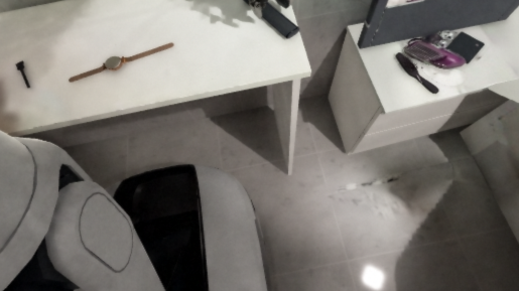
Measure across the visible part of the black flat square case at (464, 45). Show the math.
True span ~ 7.9 cm
Endpoints: (455, 38), (476, 54)
Span in pixels = sqrt((476 - 455)**2 + (54 - 38)**2) = 26 px
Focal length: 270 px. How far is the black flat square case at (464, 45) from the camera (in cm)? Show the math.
Distance from the camera = focal length * true span / span in pixels = 270 * 7.9 / 26 = 82.0 cm
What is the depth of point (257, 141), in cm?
131.1
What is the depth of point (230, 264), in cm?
76.8
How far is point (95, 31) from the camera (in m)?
0.59
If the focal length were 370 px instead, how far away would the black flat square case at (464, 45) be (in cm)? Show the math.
Distance from the camera = focal length * true span / span in pixels = 370 * 7.9 / 26 = 112.4 cm
